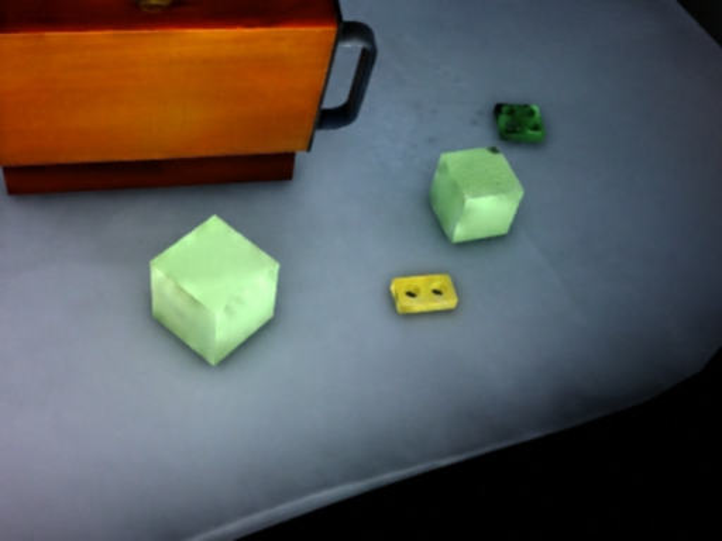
Need the farther of the yellow block at [399, 286] and the green cube at [206, 302] from the camera. Answer in a sentence.
The yellow block is deeper.
Need the farther of the green block at [474, 182] and the spot at [607, 459] from the camera. Answer in a sentence.
The green block at [474, 182] is deeper.
Need the farther of the spot at [491, 154] and the spot at [37, 99] from the camera. Answer in a sentence.
The spot at [491, 154] is deeper.
Need the farther of the spot at [536, 200] and the spot at [58, 300] from the camera. Answer in a sentence.
The spot at [536, 200] is deeper.
What is the Euclidean distance between the yellow block at [399, 286] and the green cube at [206, 302]? Tell me briefly.
Approximately 6.2 in.
